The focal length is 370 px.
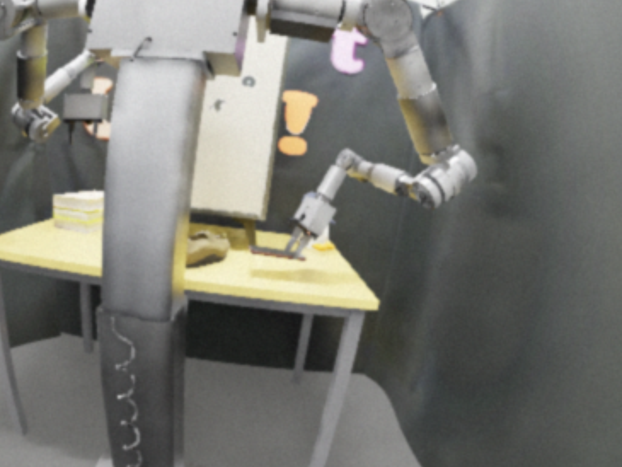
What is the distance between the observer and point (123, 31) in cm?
50.9

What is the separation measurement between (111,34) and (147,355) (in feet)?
1.930

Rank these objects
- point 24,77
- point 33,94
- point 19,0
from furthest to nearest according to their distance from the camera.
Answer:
point 33,94 → point 24,77 → point 19,0

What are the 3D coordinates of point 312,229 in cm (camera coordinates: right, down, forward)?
(0.4, -1.1, 95.5)

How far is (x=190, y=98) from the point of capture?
0.569 metres

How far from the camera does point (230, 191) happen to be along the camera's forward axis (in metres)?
1.176

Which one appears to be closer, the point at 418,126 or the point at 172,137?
the point at 172,137

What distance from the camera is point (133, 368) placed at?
2.052 feet

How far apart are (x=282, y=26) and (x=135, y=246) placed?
1.579ft

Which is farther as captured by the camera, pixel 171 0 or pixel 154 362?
pixel 154 362

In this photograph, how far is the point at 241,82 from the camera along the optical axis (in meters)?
1.114

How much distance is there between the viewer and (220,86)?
1103 millimetres

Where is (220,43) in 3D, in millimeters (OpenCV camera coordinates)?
(-142, -311, 537)

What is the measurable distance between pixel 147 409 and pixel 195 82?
641mm

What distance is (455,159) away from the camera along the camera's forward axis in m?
0.762

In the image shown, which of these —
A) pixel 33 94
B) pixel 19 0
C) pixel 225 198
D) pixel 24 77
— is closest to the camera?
pixel 19 0

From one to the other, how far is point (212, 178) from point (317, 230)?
0.424 metres

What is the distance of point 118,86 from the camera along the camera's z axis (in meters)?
0.541

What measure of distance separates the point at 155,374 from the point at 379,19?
78.1cm

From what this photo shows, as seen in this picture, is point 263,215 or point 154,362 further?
point 263,215

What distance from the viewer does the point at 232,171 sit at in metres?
1.164

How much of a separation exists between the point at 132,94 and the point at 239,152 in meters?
0.616

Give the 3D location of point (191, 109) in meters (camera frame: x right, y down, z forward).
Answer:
(-0.202, -0.215, 0.591)
